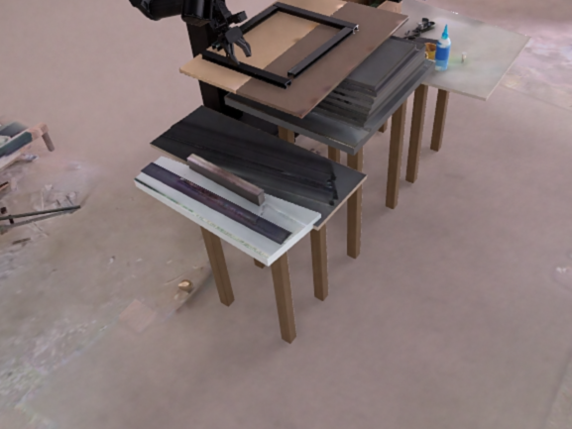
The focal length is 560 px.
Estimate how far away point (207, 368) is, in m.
2.355
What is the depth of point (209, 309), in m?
2.565
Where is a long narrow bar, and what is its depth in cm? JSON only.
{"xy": [215, 172], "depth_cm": 197.8}
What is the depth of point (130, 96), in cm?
389.0
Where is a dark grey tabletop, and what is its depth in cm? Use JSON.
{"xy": [298, 193], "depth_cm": 196.6}
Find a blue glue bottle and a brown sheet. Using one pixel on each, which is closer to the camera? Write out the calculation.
Blue glue bottle: pixel (440, 52), depth ≈ 244.2 cm
Brown sheet: pixel (309, 93), depth ≈ 205.9 cm
Depths: 205.9 < 244.2
Closer to the camera: brown sheet
